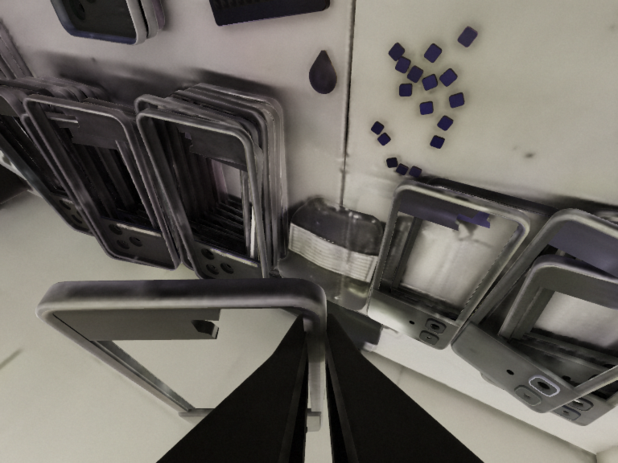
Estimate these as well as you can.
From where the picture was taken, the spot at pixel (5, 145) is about 0.30 metres away.
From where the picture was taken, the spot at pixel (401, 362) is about 0.39 metres away.
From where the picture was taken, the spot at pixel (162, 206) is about 0.29 metres away.
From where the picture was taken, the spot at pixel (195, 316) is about 0.08 metres away.
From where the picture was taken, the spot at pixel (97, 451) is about 0.33 metres away.
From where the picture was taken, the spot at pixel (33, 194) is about 0.67 metres away.
